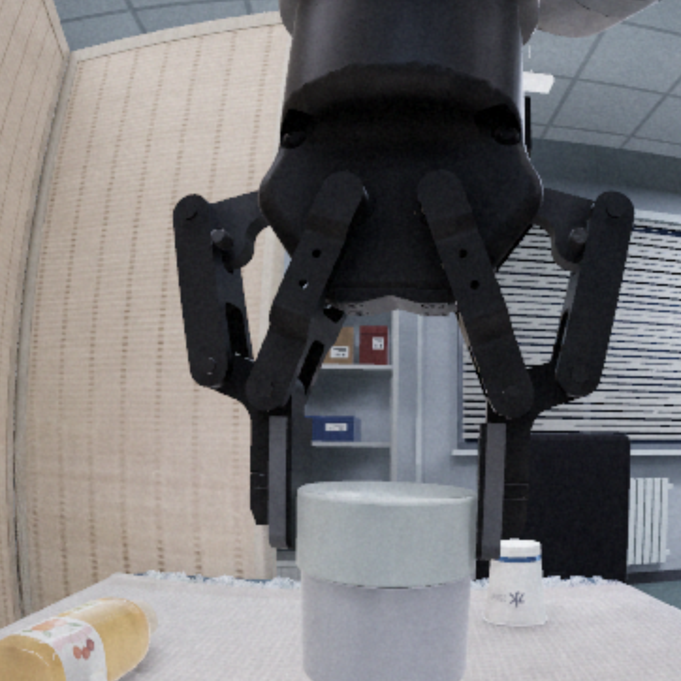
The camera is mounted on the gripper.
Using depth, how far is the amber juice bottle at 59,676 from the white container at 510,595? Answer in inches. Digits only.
17.0

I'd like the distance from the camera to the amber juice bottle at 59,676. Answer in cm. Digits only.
32.6

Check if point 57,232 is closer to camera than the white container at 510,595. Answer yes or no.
no

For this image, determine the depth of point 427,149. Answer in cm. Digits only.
17.1

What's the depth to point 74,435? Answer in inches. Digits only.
37.1

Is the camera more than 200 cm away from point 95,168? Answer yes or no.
no

